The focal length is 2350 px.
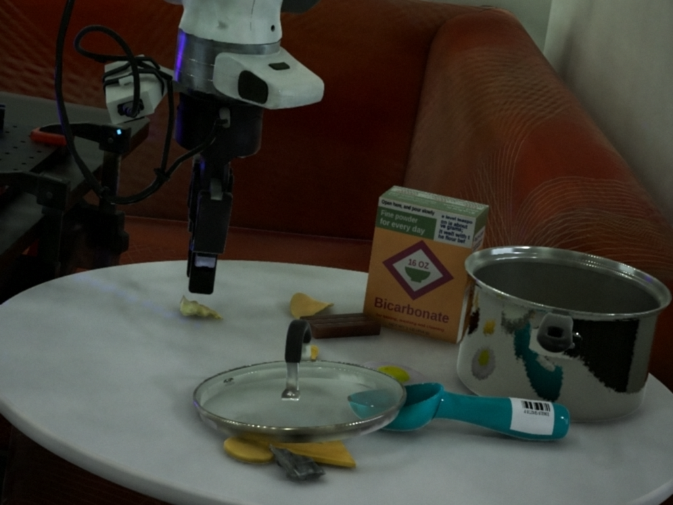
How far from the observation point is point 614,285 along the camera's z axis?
2.052m

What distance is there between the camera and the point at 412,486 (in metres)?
1.762

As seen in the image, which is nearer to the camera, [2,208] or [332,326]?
[332,326]

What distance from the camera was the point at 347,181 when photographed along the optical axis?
330.7 cm

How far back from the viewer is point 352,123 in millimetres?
3283

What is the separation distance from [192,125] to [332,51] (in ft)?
4.184

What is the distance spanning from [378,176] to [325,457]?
1.558 m

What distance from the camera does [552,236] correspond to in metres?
2.351

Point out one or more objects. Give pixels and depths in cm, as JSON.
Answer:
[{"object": "brown bar", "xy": [359, 325], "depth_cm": 207.3}, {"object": "glass pot lid", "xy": [316, 405], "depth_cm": 179.3}, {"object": "teal utensil", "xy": [509, 411], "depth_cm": 187.0}, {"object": "metal pot", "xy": [527, 303], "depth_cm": 191.1}, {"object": "round toy slice", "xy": [255, 454], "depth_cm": 176.4}]

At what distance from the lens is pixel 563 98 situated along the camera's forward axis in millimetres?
2828

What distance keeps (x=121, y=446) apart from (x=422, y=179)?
1.438 metres

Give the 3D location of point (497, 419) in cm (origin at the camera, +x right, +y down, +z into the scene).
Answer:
(12.9, 13.3, 186.9)

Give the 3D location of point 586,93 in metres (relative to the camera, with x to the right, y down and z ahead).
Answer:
(0.332, -0.212, 3.116)

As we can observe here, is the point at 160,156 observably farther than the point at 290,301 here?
Yes

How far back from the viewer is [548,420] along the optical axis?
1.875 meters

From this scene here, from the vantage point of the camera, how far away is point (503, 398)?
188.1 centimetres

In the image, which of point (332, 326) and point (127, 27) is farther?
point (127, 27)

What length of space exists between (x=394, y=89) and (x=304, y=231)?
23.9cm
